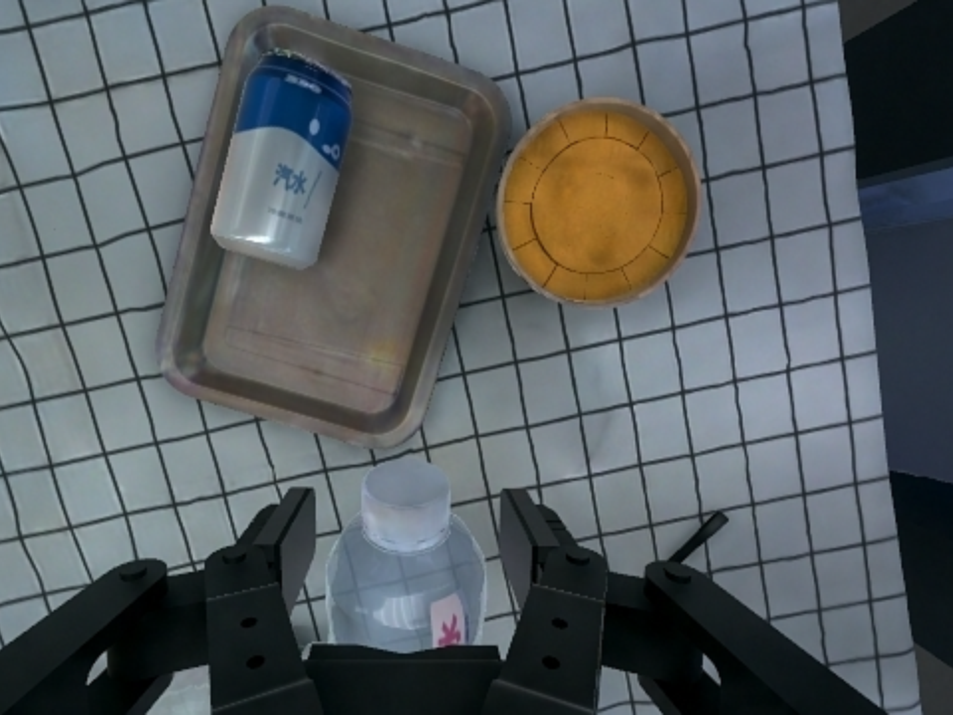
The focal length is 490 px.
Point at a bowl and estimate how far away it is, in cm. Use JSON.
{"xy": [678, 147], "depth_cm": 27.7}
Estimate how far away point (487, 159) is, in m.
0.311
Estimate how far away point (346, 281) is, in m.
0.331
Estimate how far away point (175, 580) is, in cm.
10.4
